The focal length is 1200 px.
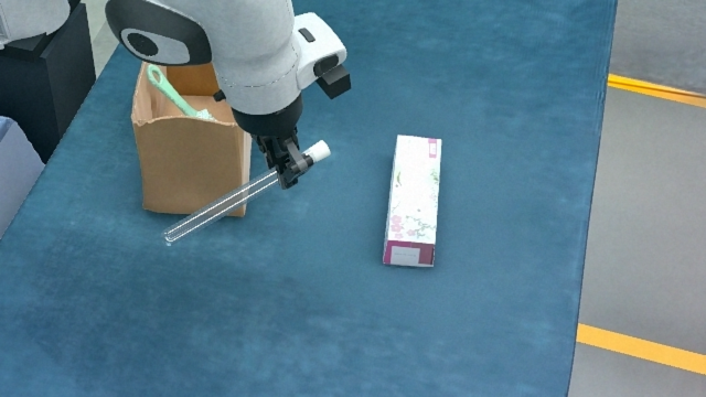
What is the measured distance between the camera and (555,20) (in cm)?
186.0

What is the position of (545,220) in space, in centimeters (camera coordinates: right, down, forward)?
(24.9, 2.8, 155.7)

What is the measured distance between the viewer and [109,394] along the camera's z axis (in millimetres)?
1340

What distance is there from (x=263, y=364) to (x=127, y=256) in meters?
0.24

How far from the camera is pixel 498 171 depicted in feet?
5.31

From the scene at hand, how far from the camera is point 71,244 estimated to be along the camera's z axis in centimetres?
149.5

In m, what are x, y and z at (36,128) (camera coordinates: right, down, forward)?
(-0.488, -0.108, 1.860)

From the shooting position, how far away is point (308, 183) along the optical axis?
1587mm

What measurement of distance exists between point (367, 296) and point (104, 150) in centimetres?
42.7

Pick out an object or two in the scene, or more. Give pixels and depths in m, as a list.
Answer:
- white long carton (417, 206): 1.504 m
- clear tube (173, 231): 1.325 m
- light green brush (184, 109): 1.549 m

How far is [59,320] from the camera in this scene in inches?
55.51

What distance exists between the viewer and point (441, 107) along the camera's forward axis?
5.593 feet

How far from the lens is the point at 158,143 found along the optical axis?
1449 millimetres

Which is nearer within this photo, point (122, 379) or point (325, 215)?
point (122, 379)

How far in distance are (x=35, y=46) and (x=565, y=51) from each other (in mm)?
778

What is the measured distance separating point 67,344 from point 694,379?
136.8cm

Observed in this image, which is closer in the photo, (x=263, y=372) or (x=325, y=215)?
(x=263, y=372)

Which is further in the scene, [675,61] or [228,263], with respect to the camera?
[675,61]
